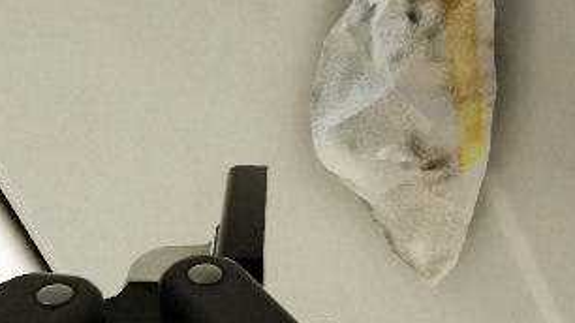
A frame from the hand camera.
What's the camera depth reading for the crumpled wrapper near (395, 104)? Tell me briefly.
I'd estimate 19.5 centimetres.
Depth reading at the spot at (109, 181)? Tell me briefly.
22.4 centimetres or so.
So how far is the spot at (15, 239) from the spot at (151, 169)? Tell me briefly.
It's about 8.1 centimetres.
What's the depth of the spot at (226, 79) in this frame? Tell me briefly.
Around 21.9 centimetres.
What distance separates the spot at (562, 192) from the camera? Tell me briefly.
About 22.7 centimetres from the camera.
